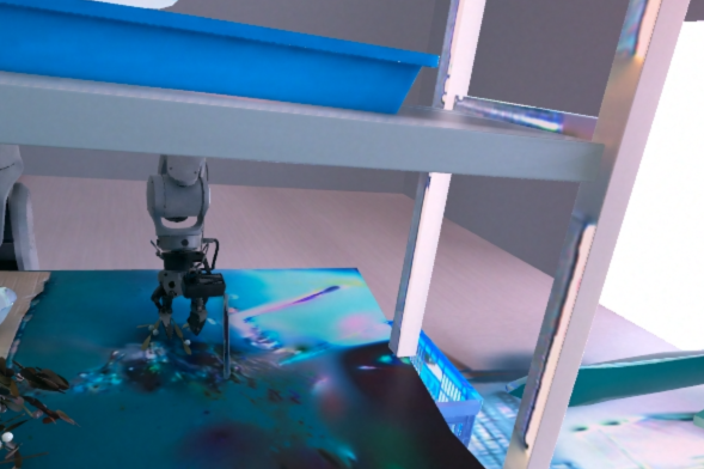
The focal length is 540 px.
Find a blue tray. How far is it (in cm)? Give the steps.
Position in the image: (114, 36)
Endpoints: (143, 85), (155, 9)
Apparent size = sqrt((155 - 143)**2 + (85 - 9)**2) = 77 px
True size ~ 7.2 cm
Depth = focal length * true size / apparent size = 540 * 7.2 / 77 = 50.5 cm
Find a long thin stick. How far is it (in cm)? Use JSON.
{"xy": [225, 341], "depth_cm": 96.8}
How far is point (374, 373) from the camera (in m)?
0.950
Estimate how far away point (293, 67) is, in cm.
53.8
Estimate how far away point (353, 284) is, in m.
1.334
